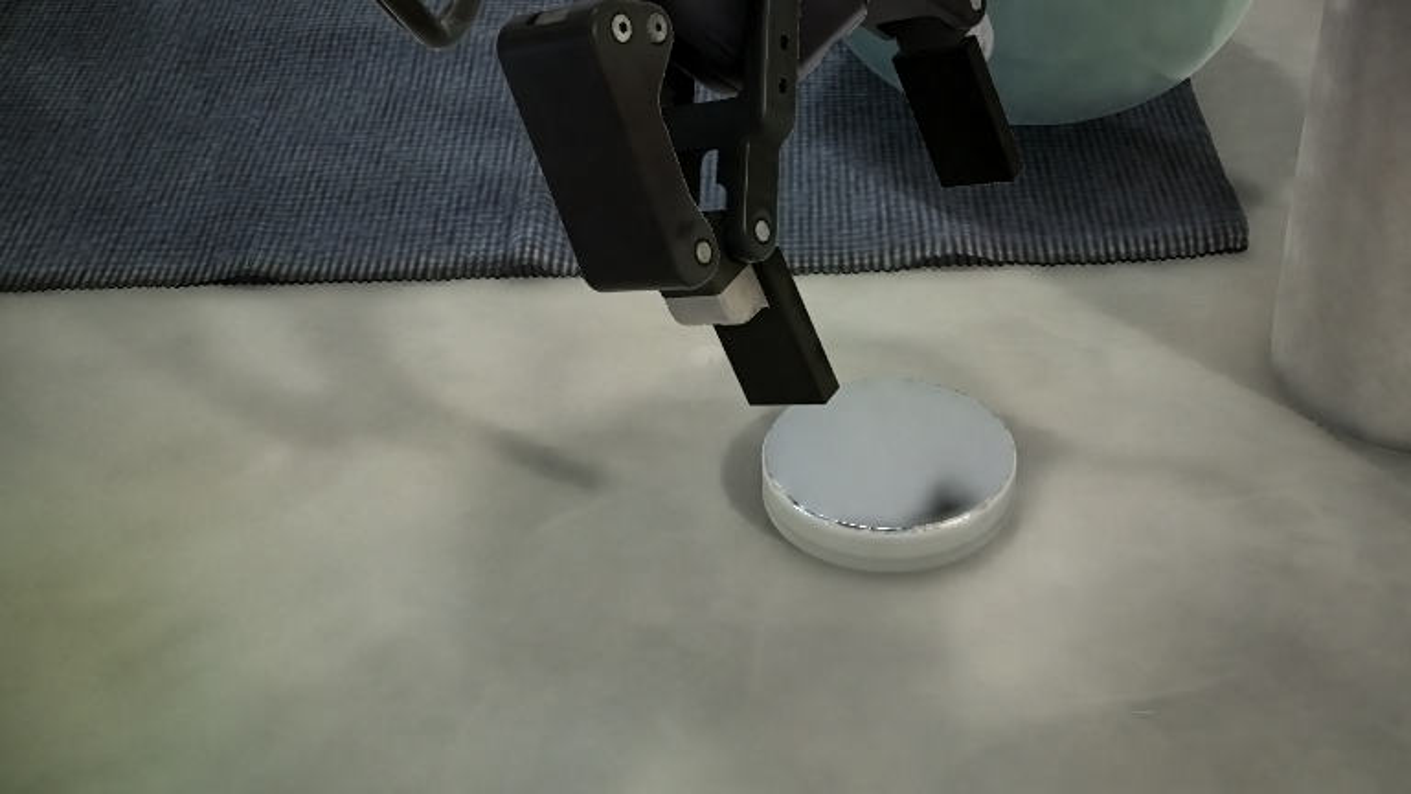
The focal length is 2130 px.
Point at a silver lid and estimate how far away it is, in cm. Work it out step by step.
Position in the image: (853, 506)
Endpoints: (762, 475), (1015, 475)
Apparent size = 1015 − 762 = 253 px
True size ≈ 6.2 cm
Distance = focal length × true size / apparent size = 2130 × 6.2 / 253 = 52.2 cm
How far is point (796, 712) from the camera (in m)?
0.47
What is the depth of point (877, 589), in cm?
50.6
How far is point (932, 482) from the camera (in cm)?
51.6
